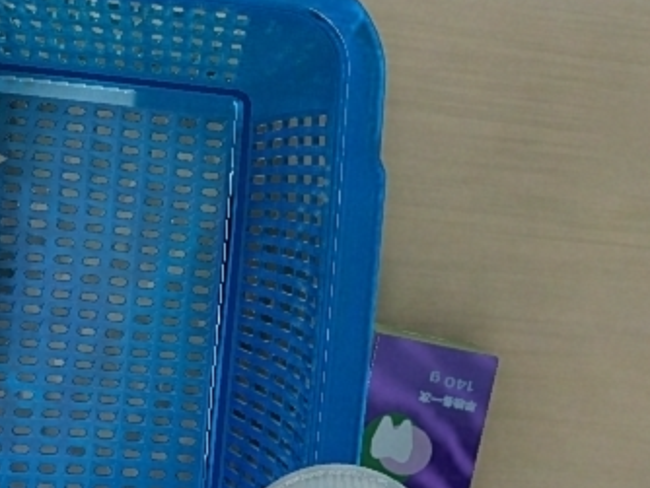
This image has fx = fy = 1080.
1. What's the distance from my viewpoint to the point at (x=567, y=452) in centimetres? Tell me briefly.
About 51.9 centimetres.
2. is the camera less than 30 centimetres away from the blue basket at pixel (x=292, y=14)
No
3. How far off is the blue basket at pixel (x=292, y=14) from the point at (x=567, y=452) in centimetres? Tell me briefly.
It's about 25.8 centimetres.
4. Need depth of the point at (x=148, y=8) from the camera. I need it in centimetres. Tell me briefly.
I'd estimate 39.7 centimetres.
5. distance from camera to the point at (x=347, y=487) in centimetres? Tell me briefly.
14.8 centimetres or so.
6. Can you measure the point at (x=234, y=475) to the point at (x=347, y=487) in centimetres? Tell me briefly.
About 33.8 centimetres.
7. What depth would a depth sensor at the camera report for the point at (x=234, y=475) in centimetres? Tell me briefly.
The camera is 47.6 centimetres from the point at (x=234, y=475).
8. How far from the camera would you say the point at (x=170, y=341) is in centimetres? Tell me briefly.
The point at (x=170, y=341) sits about 49.1 centimetres away.
